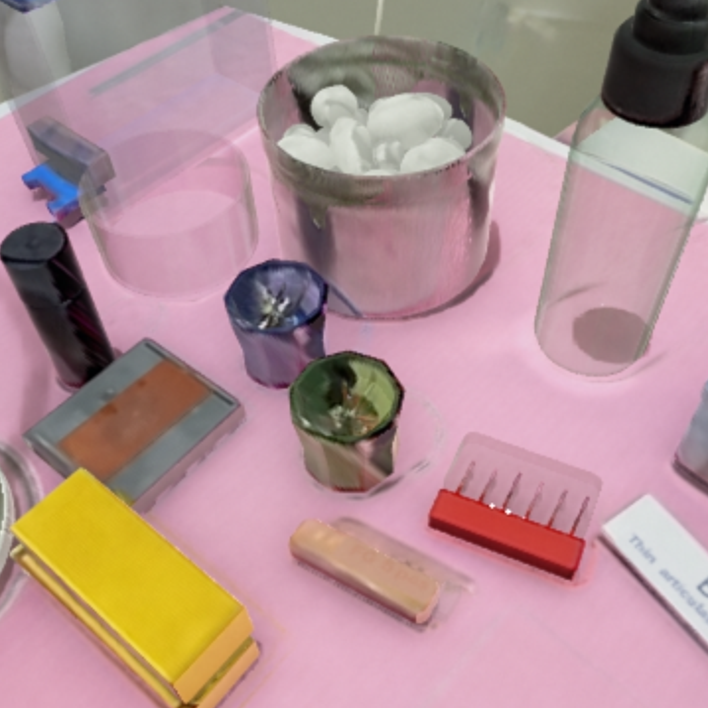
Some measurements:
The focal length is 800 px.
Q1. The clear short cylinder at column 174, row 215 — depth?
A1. About 30.1 cm.

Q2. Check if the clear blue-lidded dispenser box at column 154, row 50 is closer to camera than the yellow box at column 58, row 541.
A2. No.

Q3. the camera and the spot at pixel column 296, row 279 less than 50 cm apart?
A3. Yes.

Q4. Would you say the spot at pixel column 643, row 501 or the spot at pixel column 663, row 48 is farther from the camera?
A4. My answer is the spot at pixel column 643, row 501.

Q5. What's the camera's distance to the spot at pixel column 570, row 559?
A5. Roughly 20.3 cm from the viewpoint.

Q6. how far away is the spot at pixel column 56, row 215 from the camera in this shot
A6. Close to 29.6 cm.

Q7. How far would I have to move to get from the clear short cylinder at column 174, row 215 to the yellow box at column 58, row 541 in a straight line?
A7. They're about 14.4 cm apart.

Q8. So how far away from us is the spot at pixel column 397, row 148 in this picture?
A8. It's about 25.2 cm away.

